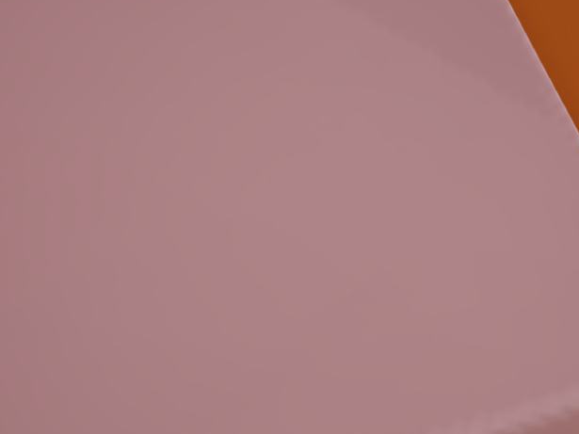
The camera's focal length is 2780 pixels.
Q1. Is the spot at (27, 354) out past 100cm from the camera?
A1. nope

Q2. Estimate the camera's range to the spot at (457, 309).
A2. 50.3cm

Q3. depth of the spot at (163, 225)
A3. 51.6cm

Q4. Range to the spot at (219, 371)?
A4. 49.8cm

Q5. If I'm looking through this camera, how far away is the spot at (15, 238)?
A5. 51.6cm

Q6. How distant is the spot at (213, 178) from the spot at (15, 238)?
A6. 3.9cm

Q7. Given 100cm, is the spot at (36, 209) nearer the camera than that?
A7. yep

